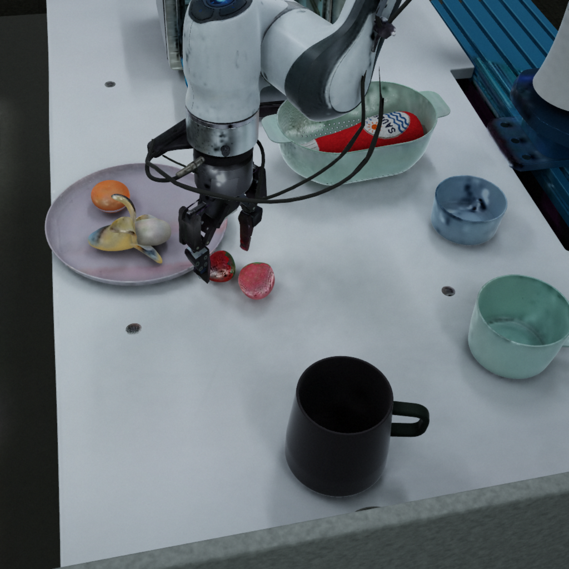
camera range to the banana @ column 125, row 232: 1118 millimeters
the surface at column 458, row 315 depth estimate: 1126 millimeters
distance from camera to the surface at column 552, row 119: 1310 millimeters
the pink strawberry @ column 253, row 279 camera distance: 1098 millimeters
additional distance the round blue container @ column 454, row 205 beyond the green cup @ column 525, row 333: 181 millimeters
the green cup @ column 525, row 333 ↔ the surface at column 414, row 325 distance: 154 millimeters
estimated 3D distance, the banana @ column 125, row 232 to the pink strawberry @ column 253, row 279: 192 millimeters
